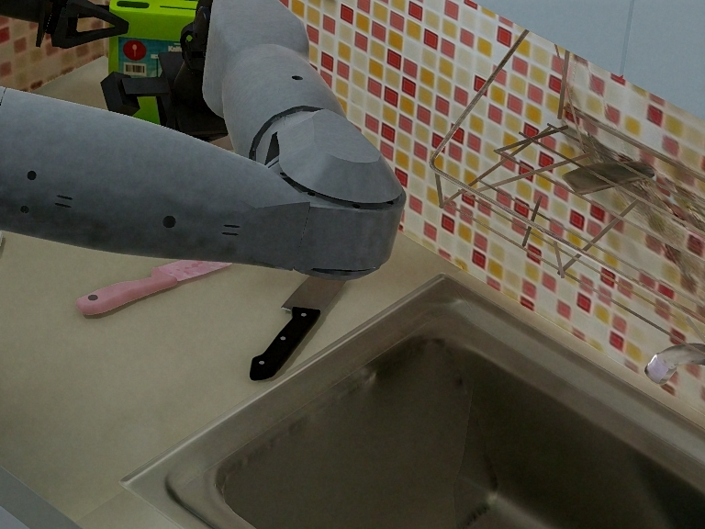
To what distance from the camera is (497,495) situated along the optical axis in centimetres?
251.8

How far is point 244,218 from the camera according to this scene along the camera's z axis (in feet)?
5.831

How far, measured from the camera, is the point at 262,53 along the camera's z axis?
2049 mm

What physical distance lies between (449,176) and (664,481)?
42.9 cm

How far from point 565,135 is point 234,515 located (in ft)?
1.710

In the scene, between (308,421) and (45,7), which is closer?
(308,421)

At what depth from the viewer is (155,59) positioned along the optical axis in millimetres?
2610

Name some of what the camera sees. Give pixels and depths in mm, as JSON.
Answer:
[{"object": "wire dish rack", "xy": [585, 174], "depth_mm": 2259}, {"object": "pink knife", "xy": [169, 273], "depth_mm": 2510}]

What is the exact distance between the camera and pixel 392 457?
251.3 centimetres

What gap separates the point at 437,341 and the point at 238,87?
0.557 m

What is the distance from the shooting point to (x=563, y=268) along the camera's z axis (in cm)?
214.9

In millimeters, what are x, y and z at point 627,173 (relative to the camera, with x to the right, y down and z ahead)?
(282, -94, 2265)

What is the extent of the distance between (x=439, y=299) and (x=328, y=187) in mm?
715

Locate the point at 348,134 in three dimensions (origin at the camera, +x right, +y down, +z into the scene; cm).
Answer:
(-0.4, -11.0, 187.2)

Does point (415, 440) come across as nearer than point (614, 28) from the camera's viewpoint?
No

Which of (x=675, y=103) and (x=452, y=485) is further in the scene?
(x=452, y=485)

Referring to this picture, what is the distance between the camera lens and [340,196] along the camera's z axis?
180.6 cm

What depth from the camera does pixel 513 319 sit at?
8.154 ft
